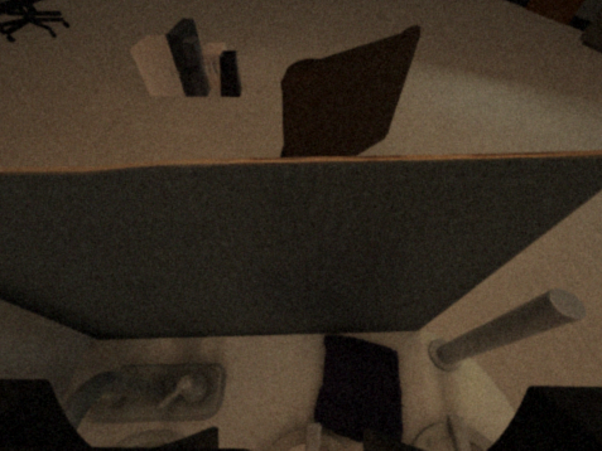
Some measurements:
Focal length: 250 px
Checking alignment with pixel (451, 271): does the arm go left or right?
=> Right
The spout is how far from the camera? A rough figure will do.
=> About 19 cm
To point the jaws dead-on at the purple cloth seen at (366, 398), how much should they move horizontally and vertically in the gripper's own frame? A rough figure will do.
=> Right 9 cm, then down 15 cm
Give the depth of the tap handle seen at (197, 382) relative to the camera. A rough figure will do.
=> About 29 cm
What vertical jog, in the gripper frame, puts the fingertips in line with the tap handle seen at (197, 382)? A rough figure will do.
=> Down 11 cm
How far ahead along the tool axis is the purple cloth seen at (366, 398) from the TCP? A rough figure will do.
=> About 17 cm
